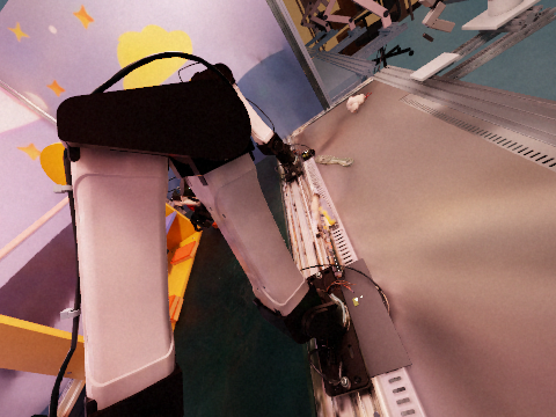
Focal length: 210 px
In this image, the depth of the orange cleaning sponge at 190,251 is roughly 33.3 inches.
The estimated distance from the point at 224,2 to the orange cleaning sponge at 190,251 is 36.3 inches.
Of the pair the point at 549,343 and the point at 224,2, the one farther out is the point at 224,2.
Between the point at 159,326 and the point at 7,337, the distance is 20.1 inches.
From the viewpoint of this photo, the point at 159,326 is 7.2 inches away.
